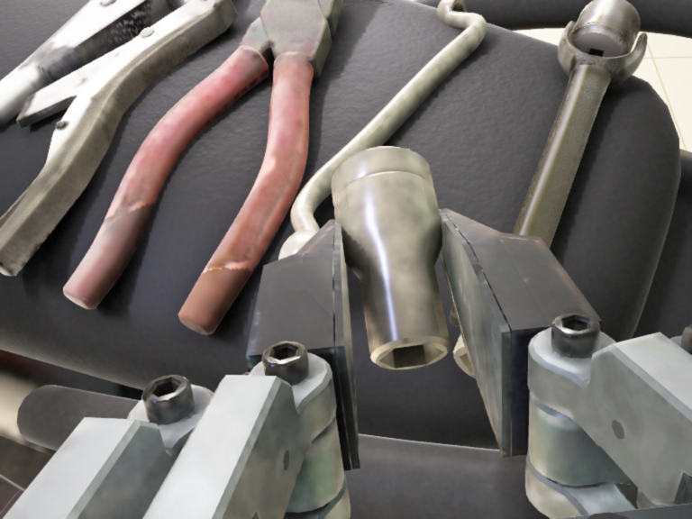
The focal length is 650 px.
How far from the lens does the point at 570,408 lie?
0.233 ft

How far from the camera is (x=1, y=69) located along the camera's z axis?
31.5cm

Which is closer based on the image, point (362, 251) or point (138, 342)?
point (362, 251)

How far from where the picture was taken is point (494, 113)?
247 mm

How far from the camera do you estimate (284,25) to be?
0.886ft

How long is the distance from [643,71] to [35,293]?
160.4 centimetres

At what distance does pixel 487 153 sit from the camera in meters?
0.23

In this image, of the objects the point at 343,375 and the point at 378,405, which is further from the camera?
the point at 378,405

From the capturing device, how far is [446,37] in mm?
284

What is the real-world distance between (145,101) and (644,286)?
0.20 meters

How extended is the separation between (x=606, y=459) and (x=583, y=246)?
142 mm

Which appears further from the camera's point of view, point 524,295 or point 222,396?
point 524,295

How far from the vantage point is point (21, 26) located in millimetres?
354

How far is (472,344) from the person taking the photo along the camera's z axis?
0.344ft

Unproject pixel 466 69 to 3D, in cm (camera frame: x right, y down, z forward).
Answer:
(4.9, -7.7, 26.6)

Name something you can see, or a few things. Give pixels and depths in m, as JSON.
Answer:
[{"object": "silver socket", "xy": [400, 303], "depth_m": 0.116}, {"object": "silver wrench", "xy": [305, 224], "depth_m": 0.201}, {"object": "red-handled pliers", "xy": [301, 23], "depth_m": 0.269}, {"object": "silver locking pliers", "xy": [116, 43], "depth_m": 0.293}]

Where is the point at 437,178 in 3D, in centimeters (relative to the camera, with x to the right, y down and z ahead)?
(3.2, -2.8, 22.9)

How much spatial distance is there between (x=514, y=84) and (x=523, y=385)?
0.650ft
